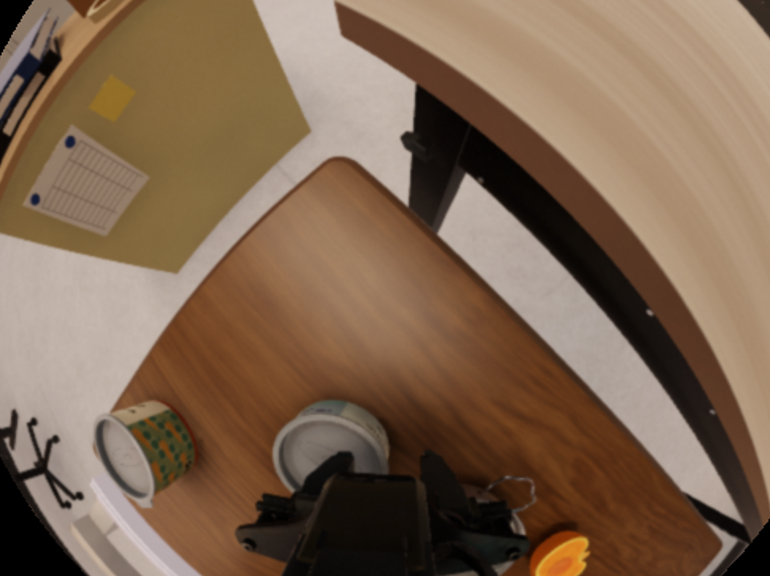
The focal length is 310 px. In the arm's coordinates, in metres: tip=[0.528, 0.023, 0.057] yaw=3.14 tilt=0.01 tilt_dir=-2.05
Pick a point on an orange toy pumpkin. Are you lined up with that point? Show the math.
Orange toy pumpkin: pixel (563, 565)
Going straight down, the gripper lands at: (391, 442)
Gap right in the picture ≈ 0.124 m
Gap up in the picture ≈ -0.118 m
Picture right, in the arm's axes = (cos(yaw), sin(yaw)) = (cos(3.14), sin(3.14)) = (-1.000, 0.002)
Picture up, in the arm's axes = (-sin(yaw), cos(yaw)) = (-0.002, -1.000)
Move = gap right × picture right + gap up × picture up = 0.124 × (-1.000, 0.002) + (-0.118) × (-0.002, -1.000) = (-0.124, 0.118) m
Target = tip + move = (0.528, 0.023) + (-0.124, 0.118) = (0.404, 0.141) m
Distance to move = √((-0.124)² + 0.118²) = 0.171 m
Lined up (within 0.02 m)? 0.171 ≥ 0.02, so no
